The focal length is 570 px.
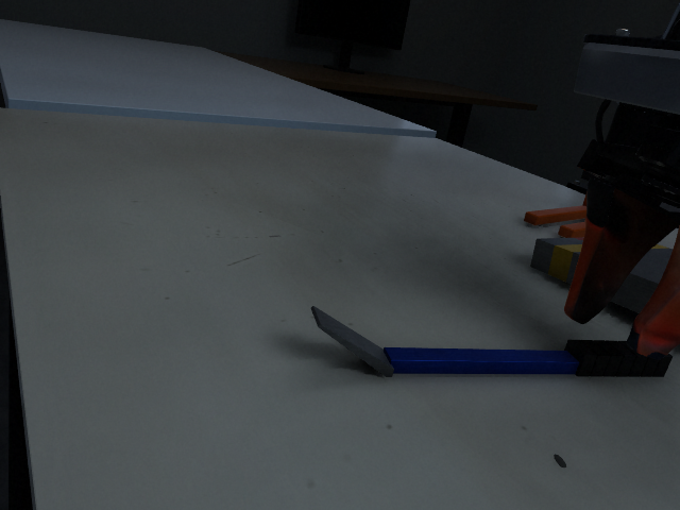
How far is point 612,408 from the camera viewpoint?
28.6 cm

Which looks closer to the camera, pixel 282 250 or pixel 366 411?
pixel 366 411

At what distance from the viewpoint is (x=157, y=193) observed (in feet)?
1.575

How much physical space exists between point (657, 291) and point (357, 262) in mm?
195

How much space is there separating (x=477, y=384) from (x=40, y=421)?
19.5 cm

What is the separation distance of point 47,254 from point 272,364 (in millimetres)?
168

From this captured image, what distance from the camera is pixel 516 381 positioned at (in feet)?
0.965

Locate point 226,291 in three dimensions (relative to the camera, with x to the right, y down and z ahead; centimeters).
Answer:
(-6.7, 2.2, 33.4)

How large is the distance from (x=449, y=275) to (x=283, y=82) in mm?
1104

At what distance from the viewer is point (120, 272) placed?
334mm

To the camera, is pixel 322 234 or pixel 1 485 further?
pixel 1 485

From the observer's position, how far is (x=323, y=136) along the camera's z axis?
0.863 meters

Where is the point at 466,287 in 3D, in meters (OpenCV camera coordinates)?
(0.090, 0.023, 0.402)

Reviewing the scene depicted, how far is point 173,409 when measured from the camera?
23.0cm

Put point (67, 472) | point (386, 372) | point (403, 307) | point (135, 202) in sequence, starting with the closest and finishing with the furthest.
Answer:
point (67, 472)
point (386, 372)
point (403, 307)
point (135, 202)

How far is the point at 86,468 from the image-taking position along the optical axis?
195mm

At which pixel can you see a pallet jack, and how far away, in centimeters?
(533,220), 57.4 centimeters

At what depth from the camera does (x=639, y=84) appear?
235 mm
